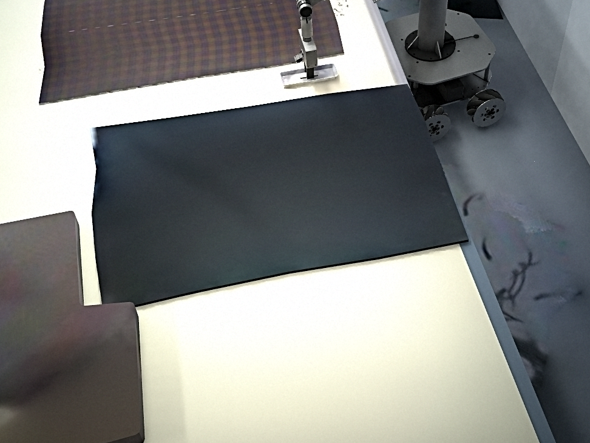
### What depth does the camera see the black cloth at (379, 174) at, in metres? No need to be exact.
Approximately 3.1 meters

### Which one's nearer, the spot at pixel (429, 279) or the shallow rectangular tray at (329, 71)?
The spot at pixel (429, 279)

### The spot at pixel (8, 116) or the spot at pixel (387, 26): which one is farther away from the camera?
The spot at pixel (387, 26)

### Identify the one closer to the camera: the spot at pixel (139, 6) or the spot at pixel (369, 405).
The spot at pixel (369, 405)

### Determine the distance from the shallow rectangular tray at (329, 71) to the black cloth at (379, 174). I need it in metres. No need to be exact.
Approximately 0.6 meters

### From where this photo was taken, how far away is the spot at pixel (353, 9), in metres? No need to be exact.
Approximately 3.7 meters

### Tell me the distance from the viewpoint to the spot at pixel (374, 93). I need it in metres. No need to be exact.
Approximately 3.4 meters

